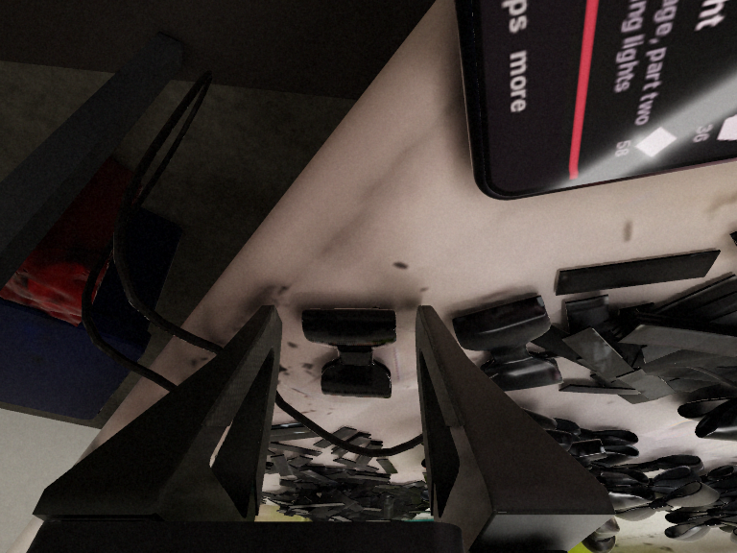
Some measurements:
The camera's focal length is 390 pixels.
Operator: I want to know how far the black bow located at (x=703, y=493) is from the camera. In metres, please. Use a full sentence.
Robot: The estimated depth of the black bow located at (x=703, y=493) from the camera is 0.252 m.
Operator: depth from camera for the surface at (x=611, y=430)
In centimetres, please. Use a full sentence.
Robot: The surface at (x=611, y=430) lies at roughly 23.2 cm from the camera.
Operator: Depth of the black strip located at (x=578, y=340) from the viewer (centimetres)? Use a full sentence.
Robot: In this image, the depth of the black strip located at (x=578, y=340) is roughly 14.7 cm.
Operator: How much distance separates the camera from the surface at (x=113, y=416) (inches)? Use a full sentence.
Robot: The distance between the lens and the surface at (x=113, y=416) is 9.9 in.
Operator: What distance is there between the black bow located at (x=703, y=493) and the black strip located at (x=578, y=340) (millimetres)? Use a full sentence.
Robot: The distance separating the black bow located at (x=703, y=493) and the black strip located at (x=578, y=340) is roughly 208 mm.
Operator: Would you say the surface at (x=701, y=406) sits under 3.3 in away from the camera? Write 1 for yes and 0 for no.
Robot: 0
